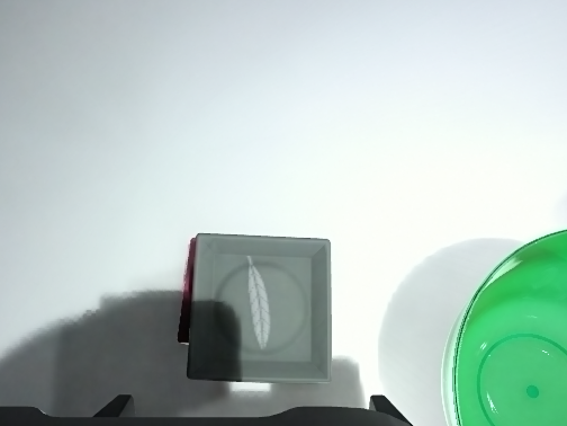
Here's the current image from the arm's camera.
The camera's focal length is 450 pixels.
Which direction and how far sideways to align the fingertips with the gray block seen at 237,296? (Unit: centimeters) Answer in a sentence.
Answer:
The TCP must translate sideways to align with the gray block seen at 237,296, by 0.8 cm to the left.
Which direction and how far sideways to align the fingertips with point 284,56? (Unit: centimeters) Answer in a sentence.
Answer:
The TCP must translate sideways to align with point 284,56, by 1.1 cm to the right.
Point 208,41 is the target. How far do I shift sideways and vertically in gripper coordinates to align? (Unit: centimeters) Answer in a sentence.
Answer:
Aligning the claw with point 208,41 in the gripper's frame takes 4.5 cm to the left and 11.3 cm up.
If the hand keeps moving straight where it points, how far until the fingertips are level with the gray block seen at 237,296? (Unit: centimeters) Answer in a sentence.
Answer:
Only counting the approach direction, the gray block seen at 237,296 is forward of the fingertip plane by 4.4 cm.
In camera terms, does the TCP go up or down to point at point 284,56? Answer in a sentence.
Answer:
As shown by the wrist cam, the gripper reaches point 284,56 in aim by moving up.
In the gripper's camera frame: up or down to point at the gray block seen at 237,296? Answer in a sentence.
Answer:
In the camera picture, the vertical way to aim at the gray block seen at 237,296 is up.
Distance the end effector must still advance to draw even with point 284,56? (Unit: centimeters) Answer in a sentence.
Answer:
Point 284,56 lies ahead of the gripper tips, along the gripper axis, by 24.5 cm.
